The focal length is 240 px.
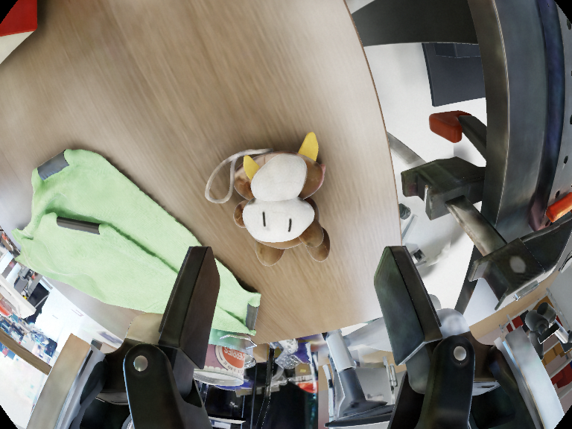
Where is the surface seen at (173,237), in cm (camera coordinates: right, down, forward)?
(-8.1, 1.7, 15.8)

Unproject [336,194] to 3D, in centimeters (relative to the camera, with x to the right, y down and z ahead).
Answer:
(3.1, -1.2, 14.2)

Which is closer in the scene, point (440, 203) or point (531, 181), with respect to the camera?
point (531, 181)

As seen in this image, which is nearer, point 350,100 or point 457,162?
point 350,100

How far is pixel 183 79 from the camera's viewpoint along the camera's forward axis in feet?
0.32

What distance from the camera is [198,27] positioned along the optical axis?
0.08 metres

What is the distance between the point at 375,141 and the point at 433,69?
2.160 ft

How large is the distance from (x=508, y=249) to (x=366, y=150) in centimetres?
9.8

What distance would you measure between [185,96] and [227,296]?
16.1 centimetres

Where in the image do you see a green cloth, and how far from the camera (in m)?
(70,241), 0.154 m

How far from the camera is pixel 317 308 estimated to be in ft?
0.72

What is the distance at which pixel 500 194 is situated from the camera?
0.09m

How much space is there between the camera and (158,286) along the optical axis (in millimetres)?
191

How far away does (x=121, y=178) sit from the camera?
4.89 inches

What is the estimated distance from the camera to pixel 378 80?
695 millimetres

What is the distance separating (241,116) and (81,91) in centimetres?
10.6

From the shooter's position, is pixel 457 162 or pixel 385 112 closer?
pixel 457 162

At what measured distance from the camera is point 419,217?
1066mm
